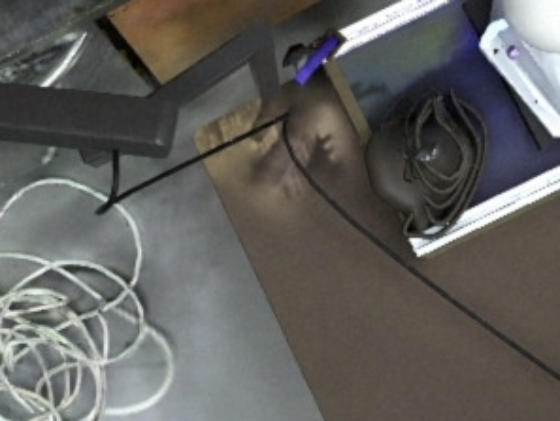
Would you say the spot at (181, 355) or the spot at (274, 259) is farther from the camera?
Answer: the spot at (181, 355)
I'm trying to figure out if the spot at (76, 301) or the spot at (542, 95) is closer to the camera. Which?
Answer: the spot at (542, 95)
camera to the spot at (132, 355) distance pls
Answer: 2.25 meters
